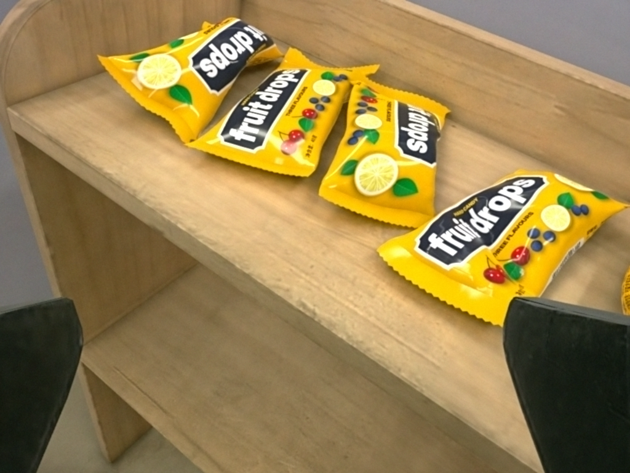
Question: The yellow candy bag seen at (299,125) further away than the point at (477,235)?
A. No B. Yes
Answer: B.

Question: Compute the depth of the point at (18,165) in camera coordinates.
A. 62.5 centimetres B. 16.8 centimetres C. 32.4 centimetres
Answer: C.

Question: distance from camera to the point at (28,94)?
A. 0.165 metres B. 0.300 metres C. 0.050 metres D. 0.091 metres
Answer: B.

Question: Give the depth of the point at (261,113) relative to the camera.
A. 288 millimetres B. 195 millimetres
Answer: A.

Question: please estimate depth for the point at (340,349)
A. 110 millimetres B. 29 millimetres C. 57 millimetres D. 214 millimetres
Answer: D.

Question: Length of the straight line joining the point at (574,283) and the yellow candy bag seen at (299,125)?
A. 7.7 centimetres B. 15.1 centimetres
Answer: B.

